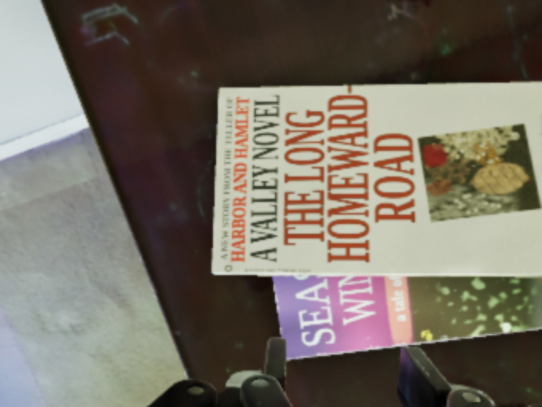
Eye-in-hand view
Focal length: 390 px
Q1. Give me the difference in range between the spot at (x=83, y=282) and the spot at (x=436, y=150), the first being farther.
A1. The gap is 82.7 centimeters.

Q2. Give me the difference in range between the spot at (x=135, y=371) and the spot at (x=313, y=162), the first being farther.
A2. The gap is 83.1 centimeters.

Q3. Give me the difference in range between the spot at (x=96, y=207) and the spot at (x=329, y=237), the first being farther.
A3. The gap is 83.0 centimeters.

